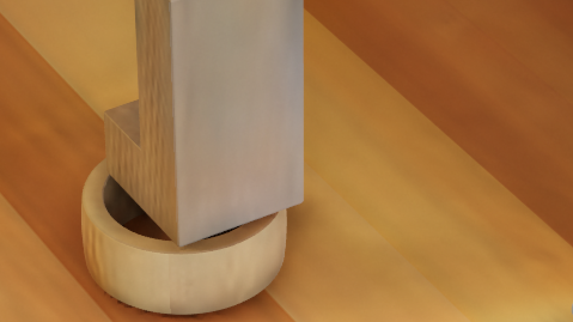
What's the 3D distance the light wooden ring at pixel (213,278) to point (242,87)? [cm] Just the number. -> 4
What's the 3D distance point (373,133) to point (225,89)? [cm] Just the number. -> 8
What's the 3D distance point (114,28) to point (46,67)? [cm] Just the number. -> 2
What's the 3D distance point (159,140) to point (512,296)? [cm] Just the number. -> 8
What's the depth to point (225,89)? [cm] Just the number. -> 51
Is the light wooden ring at pixel (213,278) less than 90 cm from the camera? -> yes
quick q: point (46,67) farther from cam than point (159,140)? -> yes
Compute the depth of point (512,296) in camera coordinates. [cm] Just the number. -> 54
